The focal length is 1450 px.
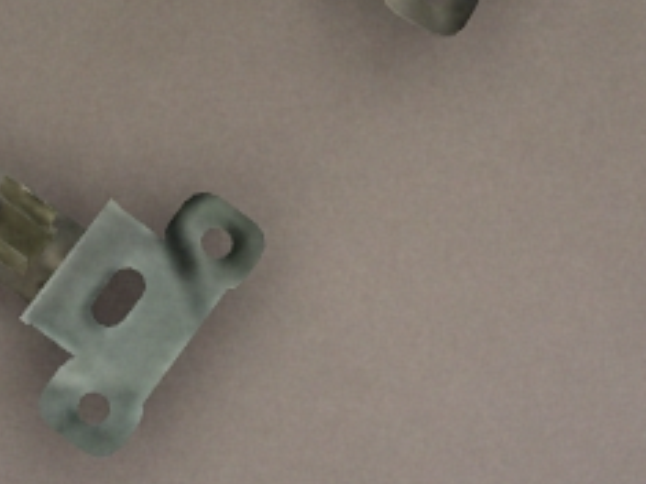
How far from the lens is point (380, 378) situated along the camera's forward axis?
0.594 ft

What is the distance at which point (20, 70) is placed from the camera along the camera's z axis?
179mm

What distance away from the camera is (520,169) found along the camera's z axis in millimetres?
187

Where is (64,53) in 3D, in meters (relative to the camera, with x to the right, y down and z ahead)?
(-0.033, -0.024, 0.180)

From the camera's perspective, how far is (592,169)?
0.188m

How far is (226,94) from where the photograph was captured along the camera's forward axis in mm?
183

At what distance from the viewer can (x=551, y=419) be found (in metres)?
0.183

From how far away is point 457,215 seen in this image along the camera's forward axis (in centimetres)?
18.5

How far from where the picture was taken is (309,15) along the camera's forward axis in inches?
7.30

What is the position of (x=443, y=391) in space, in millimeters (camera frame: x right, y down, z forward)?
(15, 19, 182)

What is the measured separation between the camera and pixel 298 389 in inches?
7.06
